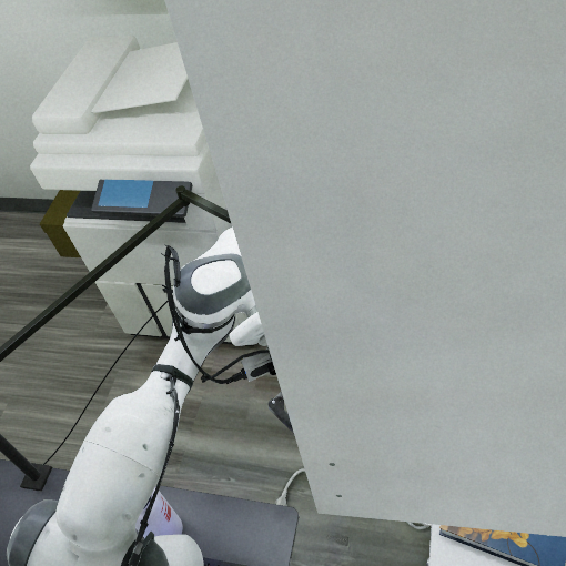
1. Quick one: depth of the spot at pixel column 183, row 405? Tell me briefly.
It's about 2685 millimeters away.
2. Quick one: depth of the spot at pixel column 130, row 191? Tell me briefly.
It's about 2096 millimeters away.
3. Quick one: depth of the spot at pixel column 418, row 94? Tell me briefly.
It's about 388 millimeters away.
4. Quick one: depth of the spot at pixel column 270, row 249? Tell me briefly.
It's about 518 millimeters away.
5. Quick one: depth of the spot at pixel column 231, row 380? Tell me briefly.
It's about 1004 millimeters away.
